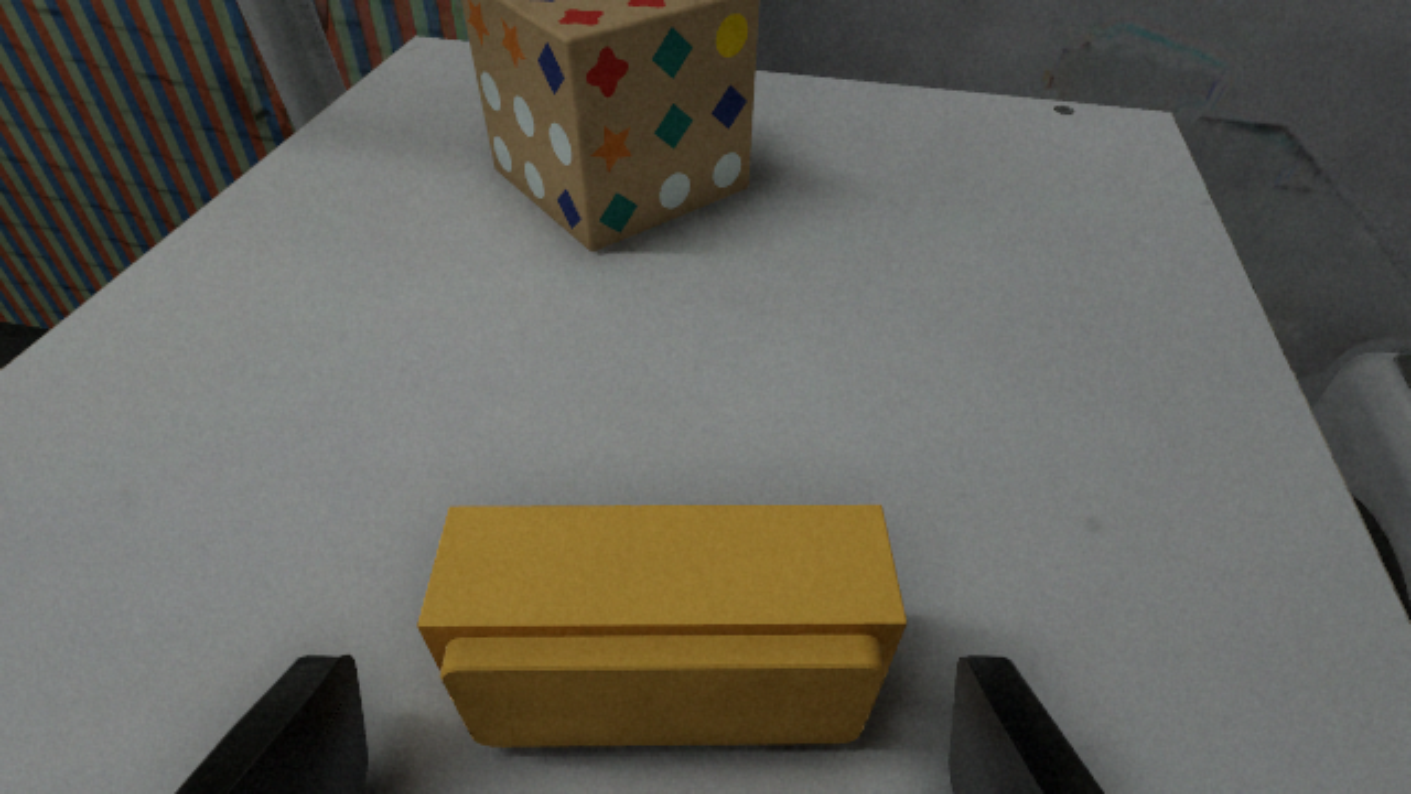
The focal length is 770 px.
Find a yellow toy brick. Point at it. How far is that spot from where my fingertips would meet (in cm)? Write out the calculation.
Where the fingertips would meet: at (660, 657), depth ≈ 12.4 cm
Yellow toy brick: at (512, 605), depth ≈ 10.2 cm
Ahead = object depth - fingertip depth = 10.2 - 12.4 = -2.2 cm
Right of the fingertips ≈ -1.8 cm
Down from the fingertips ≈ -1.4 cm
Distance = sqrt(ahead^2 + right^2 + down^2) = sqrt((-2.2)^2 + (-1.8)^2 + (-1.4)^2) = 3.2 cm
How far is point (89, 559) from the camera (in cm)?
14.3
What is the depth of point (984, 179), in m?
0.244
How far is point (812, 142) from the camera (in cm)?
26.0
